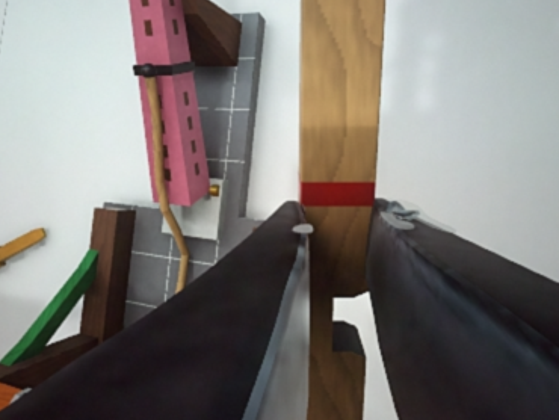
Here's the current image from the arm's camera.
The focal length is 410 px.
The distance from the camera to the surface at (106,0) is 29.3 centimeters.
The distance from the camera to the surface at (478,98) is 21.6 centimeters.
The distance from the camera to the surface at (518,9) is 20.9 centimeters.
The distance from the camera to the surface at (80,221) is 29.7 centimeters.
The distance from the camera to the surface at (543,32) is 20.6 centimeters.
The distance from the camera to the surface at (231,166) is 24.7 centimeters.
